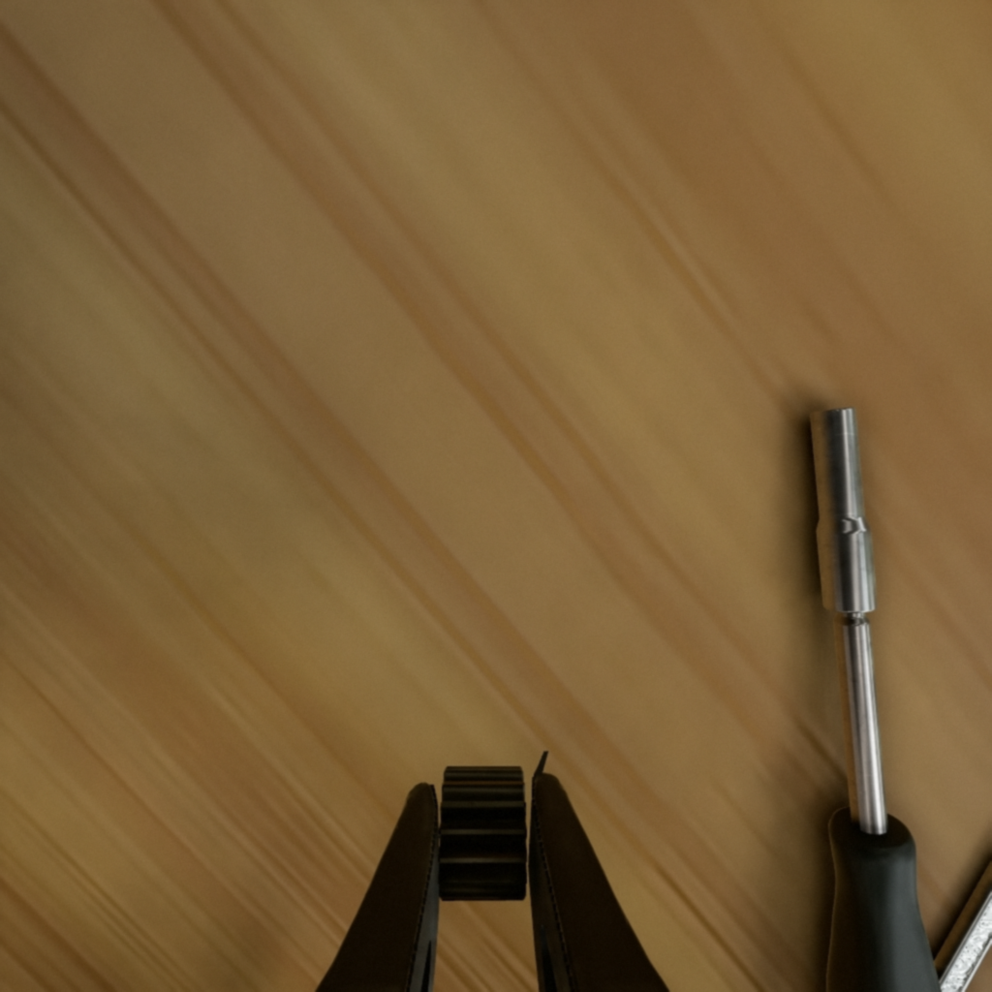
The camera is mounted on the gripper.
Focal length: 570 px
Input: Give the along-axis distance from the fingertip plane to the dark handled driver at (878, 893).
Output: Approx. 18 mm
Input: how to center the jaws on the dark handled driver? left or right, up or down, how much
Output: 96 mm right; 62 mm down
